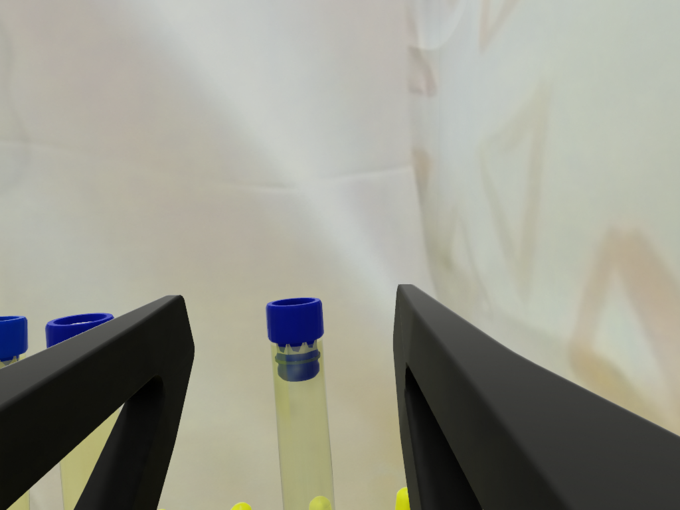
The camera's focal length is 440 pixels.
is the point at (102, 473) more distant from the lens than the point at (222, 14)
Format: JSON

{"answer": false}

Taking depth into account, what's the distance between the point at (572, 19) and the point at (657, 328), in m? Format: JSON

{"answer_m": 0.118}

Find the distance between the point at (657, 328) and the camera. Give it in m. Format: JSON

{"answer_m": 0.138}

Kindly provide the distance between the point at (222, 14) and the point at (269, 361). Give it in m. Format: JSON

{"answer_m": 0.268}

